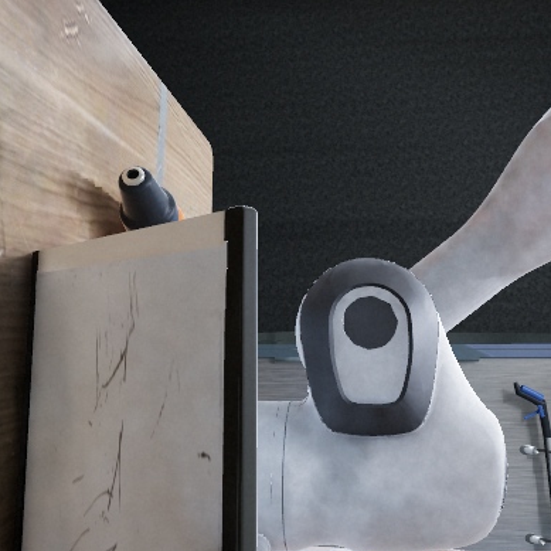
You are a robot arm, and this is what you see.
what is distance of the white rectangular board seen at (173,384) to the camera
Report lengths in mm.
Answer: About 227 millimeters.
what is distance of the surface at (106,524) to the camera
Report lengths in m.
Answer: About 0.261 meters.
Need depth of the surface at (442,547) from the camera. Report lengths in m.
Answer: About 0.292 meters.
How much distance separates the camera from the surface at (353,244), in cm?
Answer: About 191.6 centimeters.
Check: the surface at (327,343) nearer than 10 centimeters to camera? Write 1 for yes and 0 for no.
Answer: 0
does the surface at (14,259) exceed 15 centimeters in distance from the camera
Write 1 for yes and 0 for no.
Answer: 1
